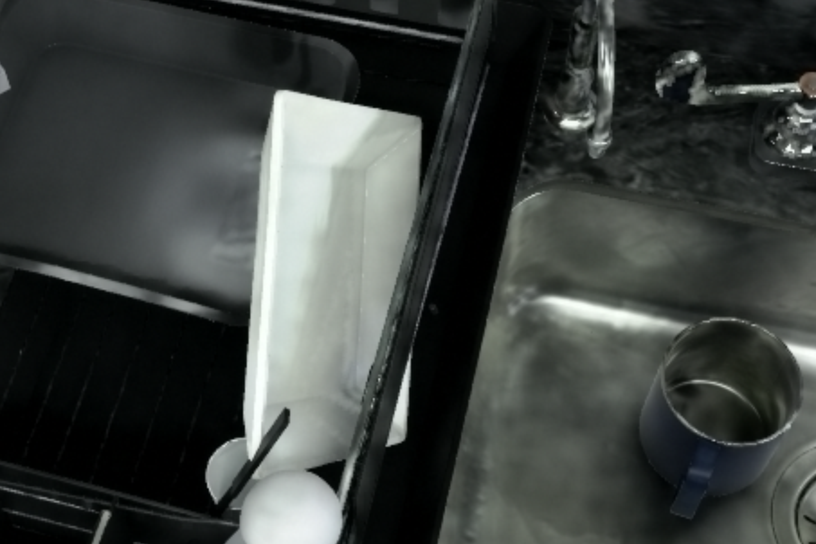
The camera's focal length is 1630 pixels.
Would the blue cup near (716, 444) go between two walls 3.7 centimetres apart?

nope

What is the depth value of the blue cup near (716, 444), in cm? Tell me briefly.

The depth of the blue cup near (716, 444) is 100.5 centimetres.

